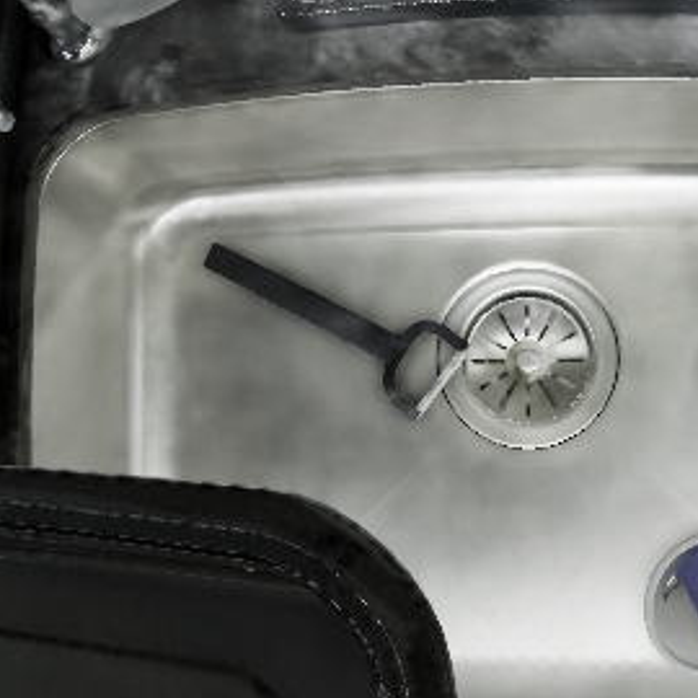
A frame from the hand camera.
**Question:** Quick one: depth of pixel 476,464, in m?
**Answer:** 0.510 meters

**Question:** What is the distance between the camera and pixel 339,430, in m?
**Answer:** 0.530 meters

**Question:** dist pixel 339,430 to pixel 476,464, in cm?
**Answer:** 9.1 centimeters

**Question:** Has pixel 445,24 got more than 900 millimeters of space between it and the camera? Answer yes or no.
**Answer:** No

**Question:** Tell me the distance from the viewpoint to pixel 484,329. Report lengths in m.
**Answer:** 0.524 meters

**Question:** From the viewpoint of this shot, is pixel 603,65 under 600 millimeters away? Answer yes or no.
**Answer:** Yes

